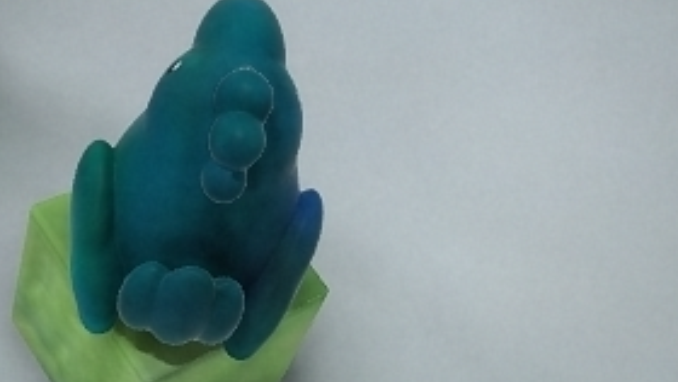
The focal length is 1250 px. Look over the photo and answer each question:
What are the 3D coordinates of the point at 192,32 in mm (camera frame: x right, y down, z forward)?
(-49, -53, 425)

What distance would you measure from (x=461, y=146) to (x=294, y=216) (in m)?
0.16

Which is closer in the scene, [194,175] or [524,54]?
[194,175]

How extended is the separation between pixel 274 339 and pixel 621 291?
0.15m

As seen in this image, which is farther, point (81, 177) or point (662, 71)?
point (662, 71)

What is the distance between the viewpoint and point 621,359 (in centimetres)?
39.7

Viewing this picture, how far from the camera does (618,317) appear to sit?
40.7 cm

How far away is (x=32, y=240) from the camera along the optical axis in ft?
1.01

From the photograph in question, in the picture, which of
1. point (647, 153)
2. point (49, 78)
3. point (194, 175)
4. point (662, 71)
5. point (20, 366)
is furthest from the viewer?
point (662, 71)

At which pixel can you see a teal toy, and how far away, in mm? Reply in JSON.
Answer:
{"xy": [223, 151], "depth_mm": 245}

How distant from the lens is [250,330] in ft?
0.94

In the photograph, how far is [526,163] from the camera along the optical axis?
0.44 metres

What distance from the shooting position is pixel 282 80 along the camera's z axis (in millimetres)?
265

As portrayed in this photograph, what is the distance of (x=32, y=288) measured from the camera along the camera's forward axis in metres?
0.32

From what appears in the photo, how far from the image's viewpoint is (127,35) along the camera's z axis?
1.365 ft

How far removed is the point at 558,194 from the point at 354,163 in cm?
7.4

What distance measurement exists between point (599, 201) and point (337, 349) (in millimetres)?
121

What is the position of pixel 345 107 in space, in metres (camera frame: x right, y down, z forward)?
(0.002, -0.028, 0.426)
